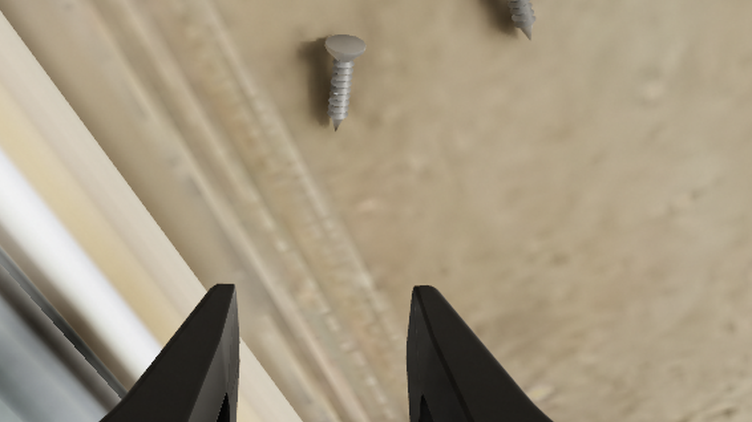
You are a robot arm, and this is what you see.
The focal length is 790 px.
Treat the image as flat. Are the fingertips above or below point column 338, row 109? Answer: below
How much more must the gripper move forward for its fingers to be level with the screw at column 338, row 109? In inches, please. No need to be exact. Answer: 2
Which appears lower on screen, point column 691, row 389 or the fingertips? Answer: point column 691, row 389
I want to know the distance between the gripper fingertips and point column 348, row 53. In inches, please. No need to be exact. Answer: 2
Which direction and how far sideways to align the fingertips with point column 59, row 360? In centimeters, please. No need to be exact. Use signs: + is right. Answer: -5
